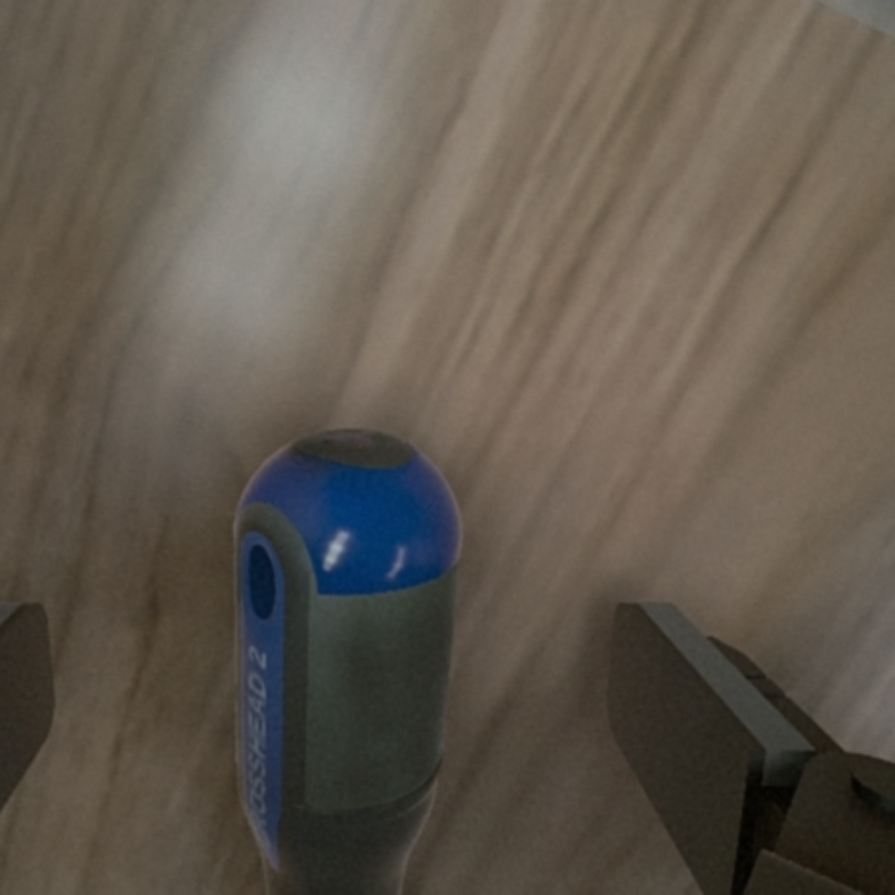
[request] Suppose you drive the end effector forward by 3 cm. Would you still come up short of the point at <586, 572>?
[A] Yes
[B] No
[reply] B
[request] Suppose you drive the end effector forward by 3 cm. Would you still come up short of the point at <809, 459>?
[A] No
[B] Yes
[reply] A
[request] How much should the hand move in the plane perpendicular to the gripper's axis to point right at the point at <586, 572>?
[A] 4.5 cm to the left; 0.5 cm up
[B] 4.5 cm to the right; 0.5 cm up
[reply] B
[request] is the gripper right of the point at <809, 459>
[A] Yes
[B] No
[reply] B
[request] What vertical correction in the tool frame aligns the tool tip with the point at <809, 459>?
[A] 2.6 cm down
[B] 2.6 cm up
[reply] B
